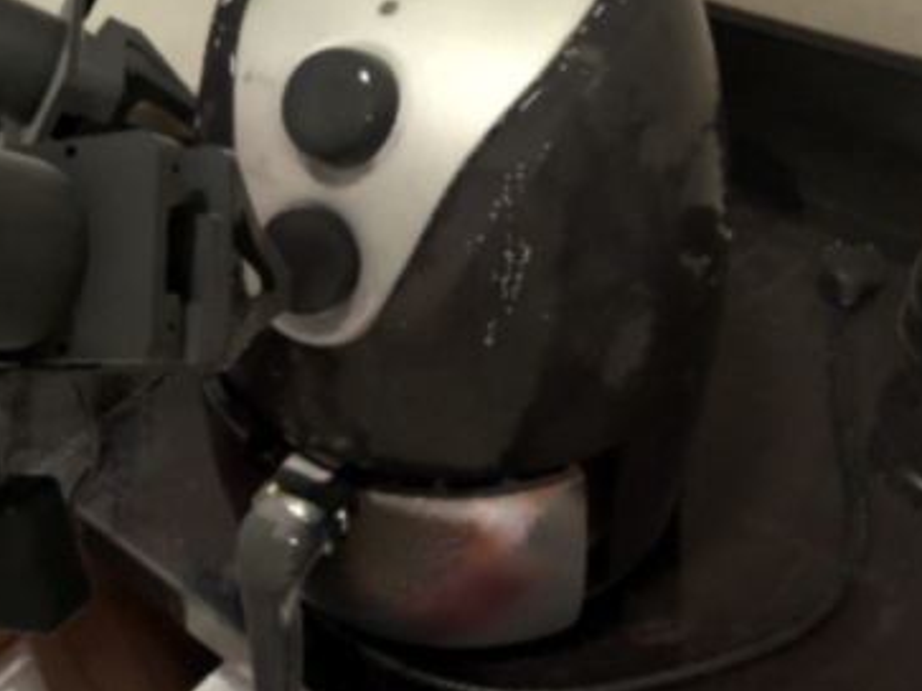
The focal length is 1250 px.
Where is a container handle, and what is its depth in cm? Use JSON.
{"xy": [285, 522], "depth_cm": 55.8}
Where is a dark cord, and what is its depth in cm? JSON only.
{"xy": [854, 262], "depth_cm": 79.3}
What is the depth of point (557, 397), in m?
0.52
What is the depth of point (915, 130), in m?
0.86
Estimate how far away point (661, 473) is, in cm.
59.3
